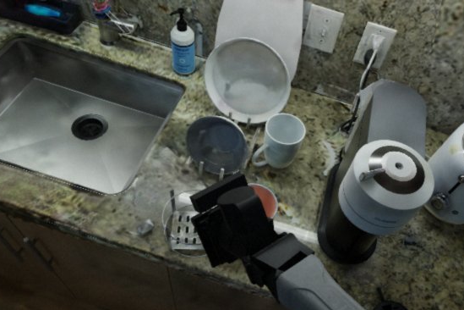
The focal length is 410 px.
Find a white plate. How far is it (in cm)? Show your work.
Location: (235, 78)
Endpoints: (218, 109), (276, 51)
Size in the image = sqrt((276 - 218)**2 + (109 - 51)**2) = 82 px
Real size ~ 21.0 cm
Distance = focal length * real size / size in the image = 410 * 21.0 / 82 = 105.0 cm
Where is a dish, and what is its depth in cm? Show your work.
Location: (203, 139)
Endpoints: (186, 145), (247, 145)
Size in the image = 247 - 186 = 61 px
Real size ~ 14.0 cm
Distance = focal length * real size / size in the image = 410 * 14.0 / 61 = 94.1 cm
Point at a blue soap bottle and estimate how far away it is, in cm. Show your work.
Location: (182, 39)
Endpoints: (181, 7), (184, 74)
Size in the image = sqrt((184 - 181)**2 + (74 - 7)**2) = 67 px
Real size ~ 18.3 cm
Distance = focal length * real size / size in the image = 410 * 18.3 / 67 = 112.0 cm
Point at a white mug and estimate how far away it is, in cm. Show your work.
Location: (292, 130)
Endpoints: (270, 165), (291, 114)
Size in the image = sqrt((291 - 270)**2 + (165 - 114)**2) = 55 px
Real size ~ 13.5 cm
Distance = focal length * real size / size in the image = 410 * 13.5 / 55 = 100.6 cm
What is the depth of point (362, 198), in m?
0.657
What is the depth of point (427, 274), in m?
0.912
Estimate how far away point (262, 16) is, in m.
0.980
